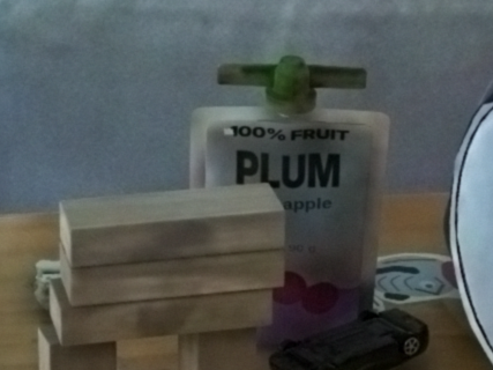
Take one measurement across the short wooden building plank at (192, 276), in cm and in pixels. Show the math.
Real span: about 7.8 cm
Edge pixels: (60, 272), (283, 280)
Span in the image = sqrt((283 - 60)^2 + (280 - 272)^2) = 223 px
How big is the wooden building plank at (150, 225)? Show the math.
Real span: about 7.8 cm
Edge pixels: (60, 234), (285, 214)
Span in the image = sqrt((285 - 60)^2 + (234 - 214)^2) = 226 px
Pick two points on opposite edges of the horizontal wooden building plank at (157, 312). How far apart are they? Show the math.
Real span: about 7.8 cm
Edge pixels: (49, 312), (272, 312)
Span in the image = 272 - 49 = 223 px
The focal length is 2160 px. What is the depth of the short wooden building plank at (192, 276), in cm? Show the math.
Depth = focal length * real span / span in the image = 2160 * 7.8 / 223 = 75.6 cm
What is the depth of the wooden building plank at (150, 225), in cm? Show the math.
Depth = focal length * real span / span in the image = 2160 * 7.8 / 226 = 74.5 cm
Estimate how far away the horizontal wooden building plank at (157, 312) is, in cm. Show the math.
Depth = focal length * real span / span in the image = 2160 * 7.8 / 223 = 75.6 cm
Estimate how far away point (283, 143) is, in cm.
87.5
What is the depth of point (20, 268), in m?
0.977
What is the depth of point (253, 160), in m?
0.878
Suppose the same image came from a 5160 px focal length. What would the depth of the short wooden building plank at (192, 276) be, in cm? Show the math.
Depth = focal length * real span / span in the image = 5160 * 7.8 / 223 = 180.5 cm
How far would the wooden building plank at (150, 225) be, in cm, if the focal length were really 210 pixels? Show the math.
Depth = focal length * real span / span in the image = 210 * 7.8 / 226 = 7.2 cm
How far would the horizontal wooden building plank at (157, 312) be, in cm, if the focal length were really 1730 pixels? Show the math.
Depth = focal length * real span / span in the image = 1730 * 7.8 / 223 = 60.5 cm
